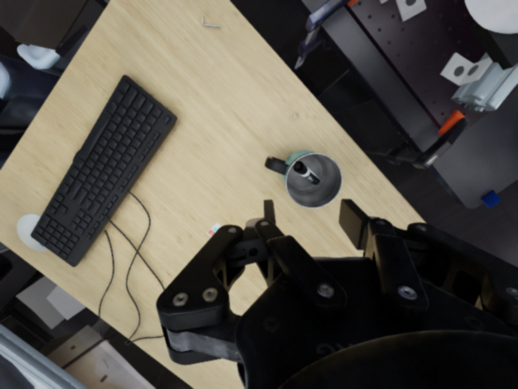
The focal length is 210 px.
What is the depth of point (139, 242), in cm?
50.6
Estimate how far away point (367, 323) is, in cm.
6.4
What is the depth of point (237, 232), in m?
0.113
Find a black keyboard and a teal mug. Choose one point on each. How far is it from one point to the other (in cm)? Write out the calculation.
Black keyboard: pixel (98, 162), depth ~ 44.0 cm
Teal mug: pixel (319, 161), depth ~ 42.6 cm
Gap across the image ~ 45.5 cm
Depth gap = 44.0 - 42.6 = 1.4 cm
Distance = sqrt(gap across the image**2 + depth gap**2) = sqrt(45.5**2 + 1.4**2) = 45.5 cm
